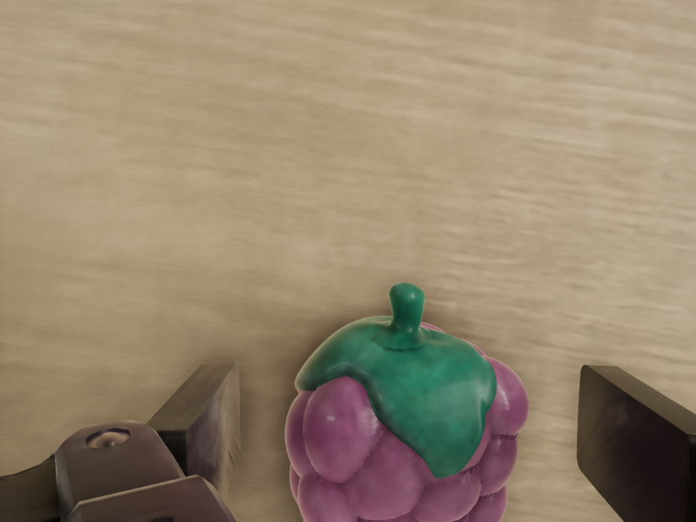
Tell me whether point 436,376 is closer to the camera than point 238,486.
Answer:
yes
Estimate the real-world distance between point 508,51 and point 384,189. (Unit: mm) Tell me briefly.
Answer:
About 43 millimeters apart.
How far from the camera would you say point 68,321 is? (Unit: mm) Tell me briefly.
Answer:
The depth is 138 millimeters.
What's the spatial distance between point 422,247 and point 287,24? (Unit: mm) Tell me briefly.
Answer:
61 millimeters or so.
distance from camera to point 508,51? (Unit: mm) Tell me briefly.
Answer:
It's 132 millimeters away.
